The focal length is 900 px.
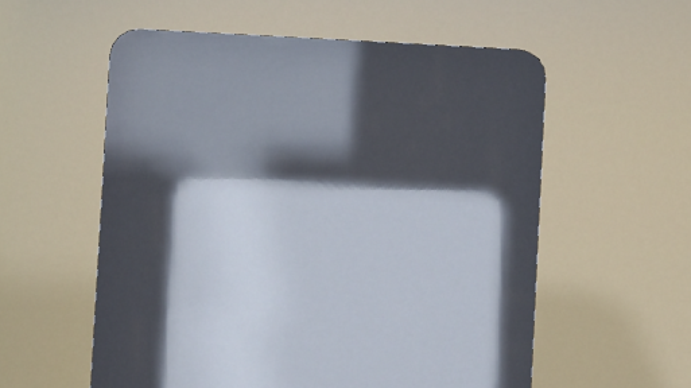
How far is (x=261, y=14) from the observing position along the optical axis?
0.10 m

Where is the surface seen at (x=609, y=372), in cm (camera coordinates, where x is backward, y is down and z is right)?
(-9.5, 1.9, 2.8)

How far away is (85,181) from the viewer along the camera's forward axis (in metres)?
0.09

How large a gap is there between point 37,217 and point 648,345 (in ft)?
0.22

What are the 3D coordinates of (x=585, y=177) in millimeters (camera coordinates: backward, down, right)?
(-96, -2, 25)

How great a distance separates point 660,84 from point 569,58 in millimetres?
10

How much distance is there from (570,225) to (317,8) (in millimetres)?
35

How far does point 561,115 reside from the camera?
96 mm

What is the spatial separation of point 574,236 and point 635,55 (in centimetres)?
2.0

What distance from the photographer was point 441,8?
9.6 centimetres

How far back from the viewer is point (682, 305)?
3.77 inches

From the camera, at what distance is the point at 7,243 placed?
0.306 feet

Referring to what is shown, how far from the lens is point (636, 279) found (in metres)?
0.10

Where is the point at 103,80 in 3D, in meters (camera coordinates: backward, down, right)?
(-0.094, -0.012, -0.026)

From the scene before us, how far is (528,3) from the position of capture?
0.10 metres

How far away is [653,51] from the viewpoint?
9.6 cm
